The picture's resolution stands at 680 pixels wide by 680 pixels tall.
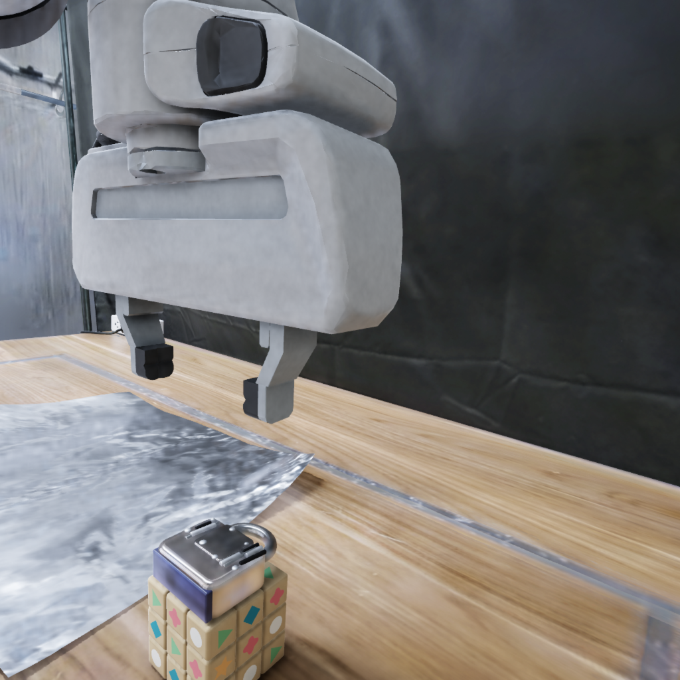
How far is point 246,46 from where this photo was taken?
0.474 feet

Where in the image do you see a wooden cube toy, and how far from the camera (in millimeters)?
(190, 645), 233 millimeters

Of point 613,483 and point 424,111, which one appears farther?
point 424,111

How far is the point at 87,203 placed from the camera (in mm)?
246

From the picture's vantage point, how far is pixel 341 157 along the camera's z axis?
147 mm

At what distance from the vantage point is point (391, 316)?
757mm

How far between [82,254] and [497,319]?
1.843 feet

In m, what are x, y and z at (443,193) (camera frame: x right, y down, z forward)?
(0.159, -0.223, 0.697)

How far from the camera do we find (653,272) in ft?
1.835

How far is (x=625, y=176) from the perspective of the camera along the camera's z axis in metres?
0.567

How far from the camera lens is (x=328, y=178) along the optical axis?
144 millimetres

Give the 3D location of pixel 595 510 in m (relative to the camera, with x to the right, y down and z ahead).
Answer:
(0.262, 0.175, 0.468)

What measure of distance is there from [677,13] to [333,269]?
64.7cm

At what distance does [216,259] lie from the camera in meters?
0.188

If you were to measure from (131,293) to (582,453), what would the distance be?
60.6 cm

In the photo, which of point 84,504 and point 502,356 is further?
point 502,356

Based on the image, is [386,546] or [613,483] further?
[613,483]

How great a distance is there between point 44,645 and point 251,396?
0.715ft
